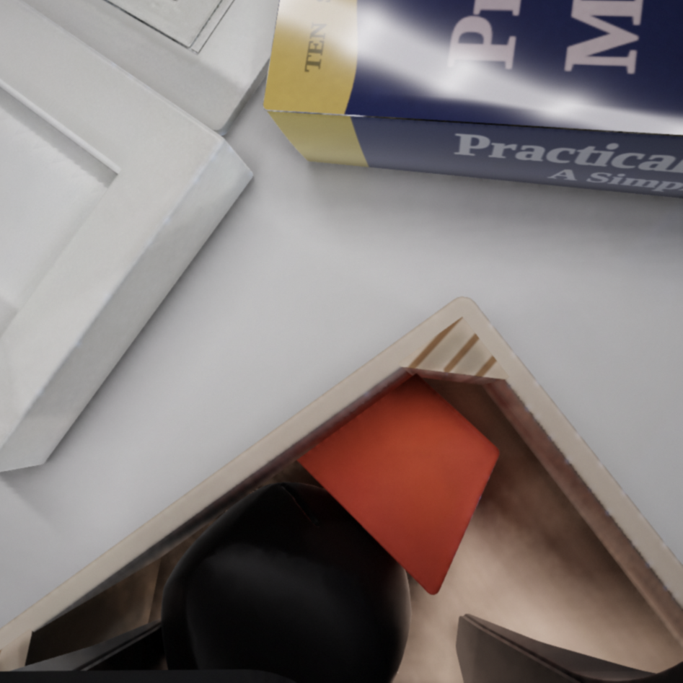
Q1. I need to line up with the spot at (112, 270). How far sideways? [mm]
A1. Laterally, the spot at (112, 270) lies away from the gripper tips by 56 millimeters to the left.

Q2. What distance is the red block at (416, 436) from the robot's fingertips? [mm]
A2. Straight-line range from the fingertips to the red block at (416, 436): 58 millimeters.

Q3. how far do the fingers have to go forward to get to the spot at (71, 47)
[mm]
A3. Looking down the gripper's axis, the fingertips are behind the spot at (71, 47) by 89 millimeters.

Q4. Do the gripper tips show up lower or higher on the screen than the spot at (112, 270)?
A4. In the frame, the gripper tips appear lower than the spot at (112, 270).

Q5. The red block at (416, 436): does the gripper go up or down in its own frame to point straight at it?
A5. For pointing at the red block at (416, 436), the required vertical shift in the tool frame is up.

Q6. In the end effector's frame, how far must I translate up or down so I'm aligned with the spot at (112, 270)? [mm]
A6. The TCP, moving up or down in the end effector's frame to center on the spot at (112, 270), needs to go 76 millimeters up.

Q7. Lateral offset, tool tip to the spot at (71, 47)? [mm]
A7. In the left-right direction, the spot at (71, 47) is displaced from the claw by 72 millimeters to the left.

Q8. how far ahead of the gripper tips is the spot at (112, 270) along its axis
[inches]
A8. The approach-axis offset between the TCP and the spot at (112, 270) is 2.0 inches.

